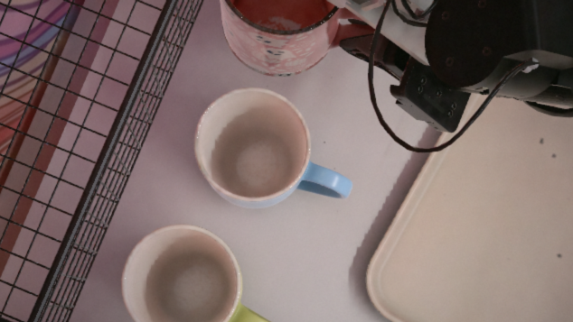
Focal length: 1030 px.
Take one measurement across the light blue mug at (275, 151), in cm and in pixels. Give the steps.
Physical span ≈ 7.8 cm
Edge pixels: (218, 194), (308, 128)
Span in the image = sqrt((308 - 218)^2 + (194 - 128)^2) = 112 px
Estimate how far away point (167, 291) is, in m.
0.808
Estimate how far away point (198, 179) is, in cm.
82.9
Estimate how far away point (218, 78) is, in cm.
83.9
